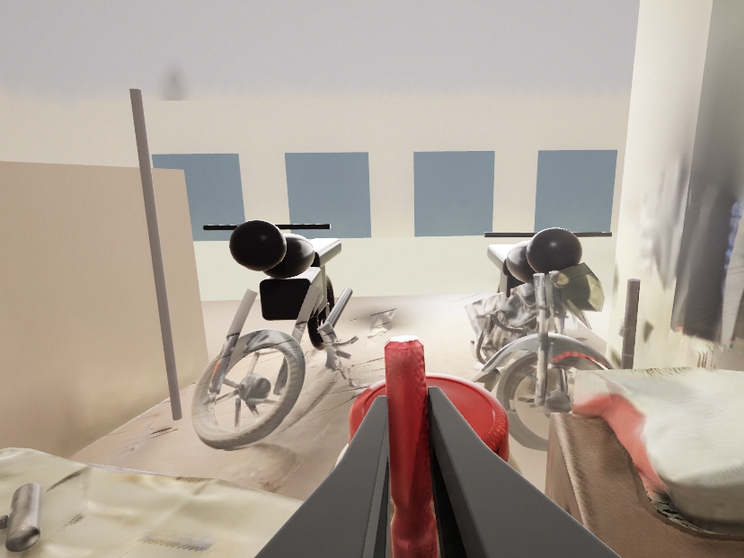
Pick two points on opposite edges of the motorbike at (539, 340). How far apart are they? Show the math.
Real size ≈ 114.2 cm
Opposite edges: (536, 232), (543, 450)
Size in the image = √((543 - 536)² + (450 - 232)²) = 218 px
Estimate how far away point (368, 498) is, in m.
0.064
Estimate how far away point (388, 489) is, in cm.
9.7
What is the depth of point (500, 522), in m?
0.054
